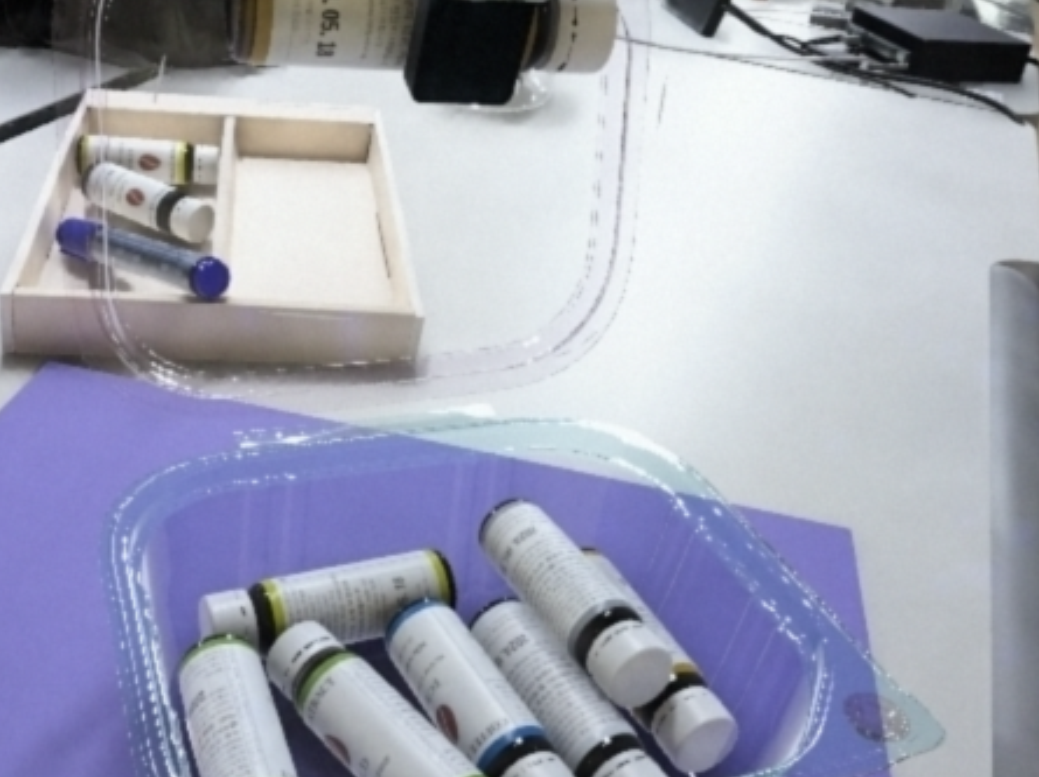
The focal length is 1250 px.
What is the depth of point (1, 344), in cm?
54.3
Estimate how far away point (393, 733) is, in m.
0.329
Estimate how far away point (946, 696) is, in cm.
40.3
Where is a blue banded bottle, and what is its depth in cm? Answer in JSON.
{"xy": [489, 701], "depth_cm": 34.2}
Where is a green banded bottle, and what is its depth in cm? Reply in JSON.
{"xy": [330, 705], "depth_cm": 34.0}
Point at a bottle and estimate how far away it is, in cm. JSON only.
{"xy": [535, 577], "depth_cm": 37.6}
